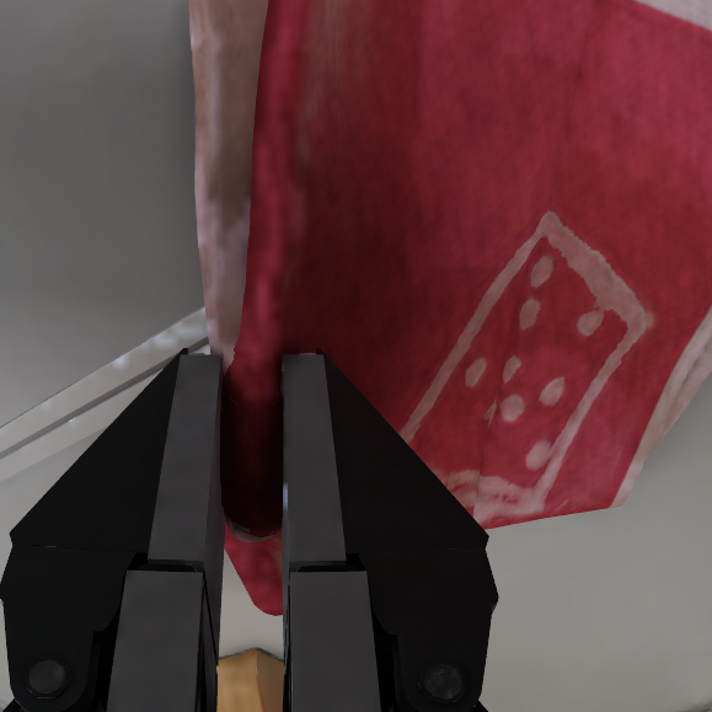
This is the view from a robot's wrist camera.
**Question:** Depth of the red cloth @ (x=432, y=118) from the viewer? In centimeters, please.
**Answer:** 10.4 centimeters.

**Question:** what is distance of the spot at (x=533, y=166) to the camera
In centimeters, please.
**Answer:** 12.1 centimeters.

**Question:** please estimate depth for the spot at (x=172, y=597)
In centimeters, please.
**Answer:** 5.9 centimeters.

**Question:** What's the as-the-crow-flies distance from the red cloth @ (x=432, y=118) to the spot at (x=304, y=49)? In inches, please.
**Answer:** 1.1 inches.

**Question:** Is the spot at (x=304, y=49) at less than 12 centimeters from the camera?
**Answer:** Yes.

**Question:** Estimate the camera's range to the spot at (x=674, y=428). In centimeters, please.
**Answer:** 20.5 centimeters.

